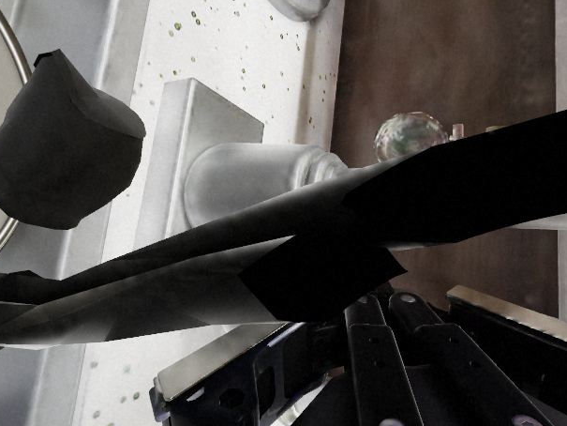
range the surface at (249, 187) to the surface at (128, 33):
8 cm.
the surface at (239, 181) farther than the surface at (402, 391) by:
5 cm.
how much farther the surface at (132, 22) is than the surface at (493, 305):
3 cm.
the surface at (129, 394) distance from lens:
14 cm.
